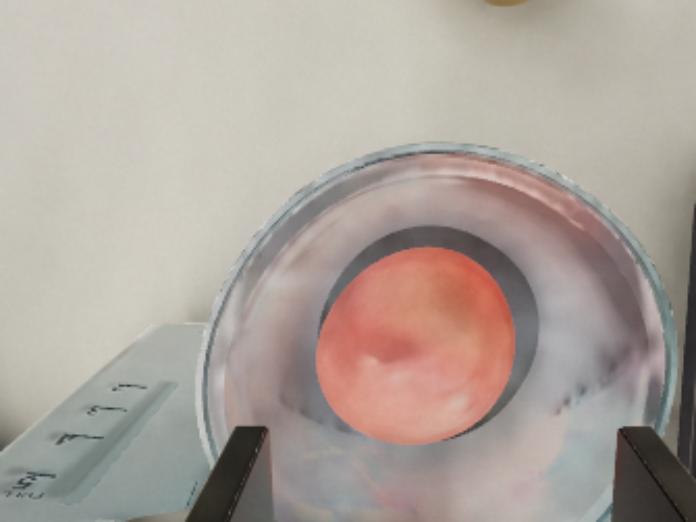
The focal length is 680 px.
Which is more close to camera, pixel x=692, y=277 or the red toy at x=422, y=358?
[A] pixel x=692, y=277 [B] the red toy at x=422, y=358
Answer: [B] the red toy at x=422, y=358
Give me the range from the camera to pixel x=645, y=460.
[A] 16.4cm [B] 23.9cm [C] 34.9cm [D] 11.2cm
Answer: [D] 11.2cm
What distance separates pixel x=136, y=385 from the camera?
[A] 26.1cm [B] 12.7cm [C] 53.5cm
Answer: [A] 26.1cm
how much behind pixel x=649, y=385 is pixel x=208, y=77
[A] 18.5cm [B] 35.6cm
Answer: [A] 18.5cm
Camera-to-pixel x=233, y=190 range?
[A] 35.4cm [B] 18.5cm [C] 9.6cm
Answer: [A] 35.4cm
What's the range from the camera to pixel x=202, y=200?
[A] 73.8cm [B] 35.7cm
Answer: [B] 35.7cm
